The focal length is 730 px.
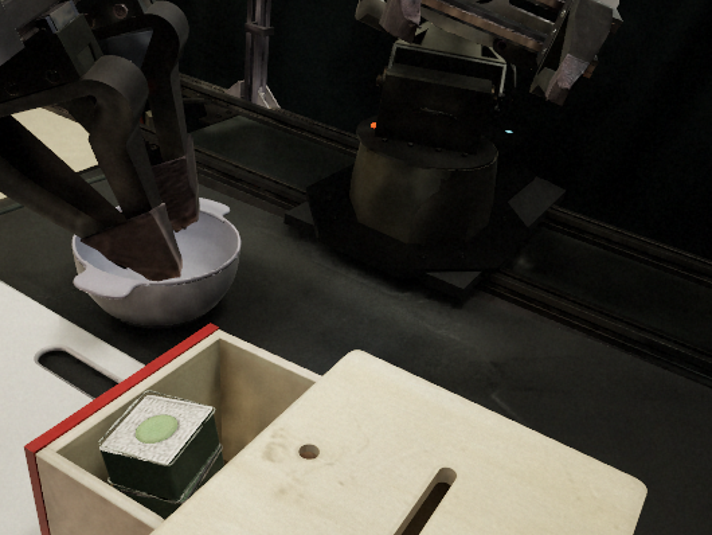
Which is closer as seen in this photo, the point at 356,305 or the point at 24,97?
the point at 24,97

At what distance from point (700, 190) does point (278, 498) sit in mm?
566

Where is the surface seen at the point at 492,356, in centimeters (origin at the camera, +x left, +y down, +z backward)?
(-10.4, 6.8, -55.4)

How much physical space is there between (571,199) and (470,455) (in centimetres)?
53.2

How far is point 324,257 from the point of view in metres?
0.650

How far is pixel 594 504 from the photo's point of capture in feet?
0.967

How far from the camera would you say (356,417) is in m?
0.323

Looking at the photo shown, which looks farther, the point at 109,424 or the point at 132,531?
the point at 109,424

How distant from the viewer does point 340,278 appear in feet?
2.044

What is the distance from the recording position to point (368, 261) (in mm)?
615

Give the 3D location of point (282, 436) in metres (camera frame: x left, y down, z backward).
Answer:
(0.031, 0.071, -0.309)

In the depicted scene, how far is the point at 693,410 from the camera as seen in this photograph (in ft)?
1.726

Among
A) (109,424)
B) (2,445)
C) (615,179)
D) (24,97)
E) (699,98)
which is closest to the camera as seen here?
(24,97)

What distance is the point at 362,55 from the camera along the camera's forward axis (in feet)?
2.749

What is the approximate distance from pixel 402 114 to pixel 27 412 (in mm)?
374

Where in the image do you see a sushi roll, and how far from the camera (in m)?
(173, 450), 0.309 m

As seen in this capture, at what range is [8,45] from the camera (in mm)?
164

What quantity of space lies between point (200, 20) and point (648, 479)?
2.572ft
